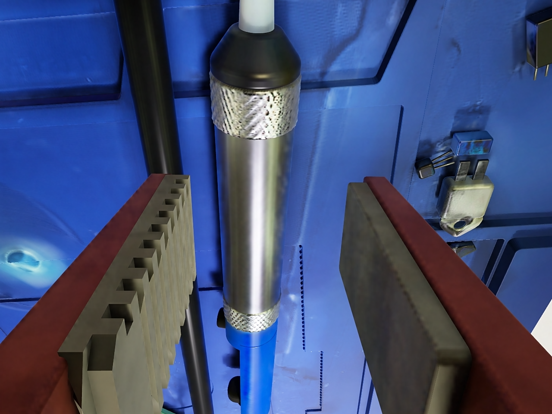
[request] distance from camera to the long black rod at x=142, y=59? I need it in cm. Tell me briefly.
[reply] The depth is 8.4 centimetres.
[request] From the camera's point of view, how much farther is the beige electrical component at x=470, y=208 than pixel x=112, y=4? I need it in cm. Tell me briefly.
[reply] My estimate is 3.3 centimetres.
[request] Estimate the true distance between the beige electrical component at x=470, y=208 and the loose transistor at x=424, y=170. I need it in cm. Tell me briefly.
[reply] Somewhere around 2.0 centimetres.
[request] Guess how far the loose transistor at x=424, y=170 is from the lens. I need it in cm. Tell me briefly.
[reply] The camera is 11.3 centimetres from the loose transistor at x=424, y=170.
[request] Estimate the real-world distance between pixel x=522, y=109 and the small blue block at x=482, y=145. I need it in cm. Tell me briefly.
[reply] I get 1.5 centimetres.
